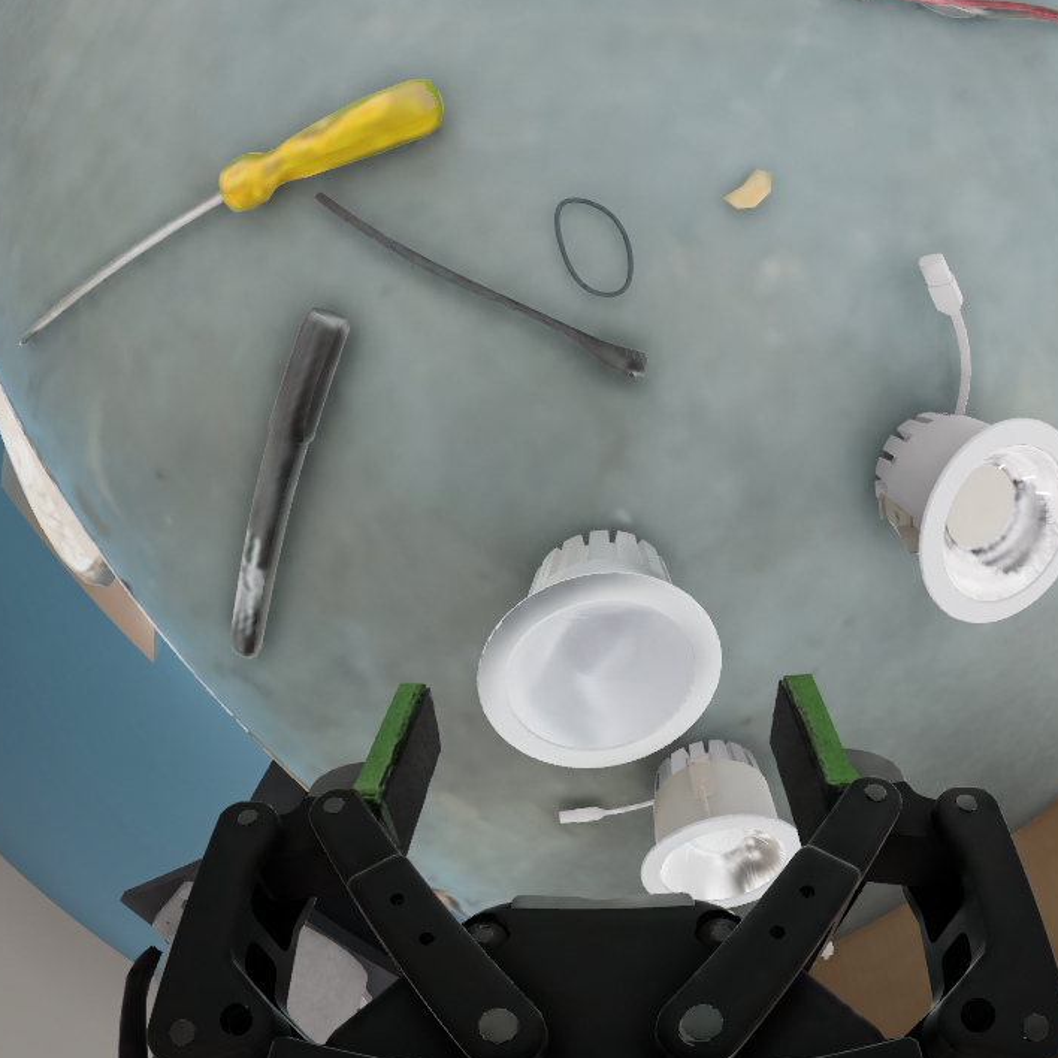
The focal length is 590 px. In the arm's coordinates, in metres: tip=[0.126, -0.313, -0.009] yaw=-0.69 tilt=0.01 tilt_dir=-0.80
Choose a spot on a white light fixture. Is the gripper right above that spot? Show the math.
White light fixture: pixel (634, 659)
Spot straight below the gripper: (604, 650)
Offset right in the image ≈ 0.009 m
Offset up in the image ≈ -0.007 m
Image right, in the arm's axes = (cos(yaw), sin(yaw)) = (cos(-0.69), sin(-0.69)) = (0.771, -0.637)
Image up, in the arm's axes = (-sin(yaw), cos(yaw)) = (0.637, 0.771)
Move = offset right × image right + offset up × image up = 0.009 × (0.771, -0.637) + (-0.007) × (0.637, 0.771) = (0.002, -0.011) m
Goal = tip + move = (0.126, -0.313) + (0.002, -0.011) = (0.128, -0.324) m
Distance to move = √(0.002² + (-0.011)²) = 0.011 m
Lined up (within 0.02 m)? 0.011 < 0.02, so yes
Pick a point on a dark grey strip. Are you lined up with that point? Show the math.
Dark grey strip: pixel (613, 353)
Spot straight below the gripper: (604, 650)
Offset right in the image ≈ 0.006 m
Offset up in the image ≈ 0.081 m
Image right, in the arm's axes = (cos(yaw), sin(yaw)) = (cos(-0.69), sin(-0.69)) = (0.771, -0.637)
Image up, in the arm's axes = (-sin(yaw), cos(yaw)) = (0.637, 0.771)
Move = offset right × image right + offset up × image up = 0.006 × (0.771, -0.637) + 0.081 × (0.637, 0.771) = (0.056, 0.059) m
Goal = tip + move = (0.126, -0.313) + (0.056, 0.059) = (0.182, -0.254) m
Distance to move = √(0.056² + 0.059²) = 0.081 m
Lined up (within 0.02 m)? 0.081 ≥ 0.02, so no
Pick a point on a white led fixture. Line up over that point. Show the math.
White led fixture: pixel (1009, 490)
Spot straight below the gripper: (604, 650)
Offset right in the image ≈ 0.132 m
Offset up in the image ≈ 0.047 m
Image right, in the arm's axes = (cos(yaw), sin(yaw)) = (cos(-0.69), sin(-0.69)) = (0.771, -0.637)
Image up, in the arm's axes = (-sin(yaw), cos(yaw)) = (0.637, 0.771)
Move = offset right × image right + offset up × image up = 0.132 × (0.771, -0.637) + 0.047 × (0.637, 0.771) = (0.132, -0.048) m
Goal = tip + move = (0.126, -0.313) + (0.132, -0.048) = (0.258, -0.361) m
Distance to move = √(0.132² + (-0.048)²) = 0.140 m
Lined up already (within 0.02 m)? 0.140 ≥ 0.02, so no
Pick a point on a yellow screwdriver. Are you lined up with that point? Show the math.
Yellow screwdriver: pixel (405, 121)
Spot straight below the gripper: (604, 650)
Offset right in the image ≈ -0.052 m
Offset up in the image ≈ 0.158 m
Image right, in the arm's axes = (cos(yaw), sin(yaw)) = (cos(-0.69), sin(-0.69)) = (0.771, -0.637)
Image up, in the arm's axes = (-sin(yaw), cos(yaw)) = (0.637, 0.771)
Move = offset right × image right + offset up × image up = -0.052 × (0.771, -0.637) + 0.158 × (0.637, 0.771) = (0.061, 0.155) m
Goal = tip + move = (0.126, -0.313) + (0.061, 0.155) = (0.187, -0.158) m
Distance to move = √(0.061² + 0.155²) = 0.167 m
Lined up (within 0.02 m)? 0.167 ≥ 0.02, so no
